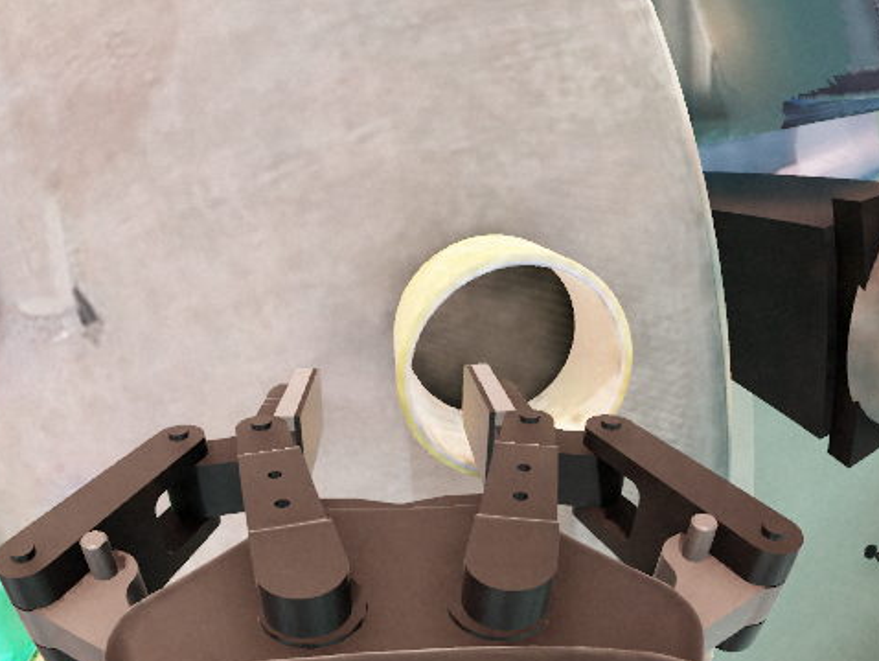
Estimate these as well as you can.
To line the gripper up with the yellow tape roll at x=604, y=336, it should move 8.2 centimetres right and 1.0 centimetres up.
The side-to-side move that centers the gripper on pixel x=861, y=212 is 24.8 centimetres right.
Only counting the approach direction, pixel x=740, y=212 is forward of the fingertip plane by 15.4 centimetres.
The distance between the camera and the yellow tape roll at x=604, y=336 comes out to 18.5 centimetres.
The sideways and vertical offset from the gripper's axis to pixel x=740, y=212 is 24.4 centimetres right and 5.9 centimetres up.
For pointing at pixel x=861, y=212, the required shift in the wrist image is up.
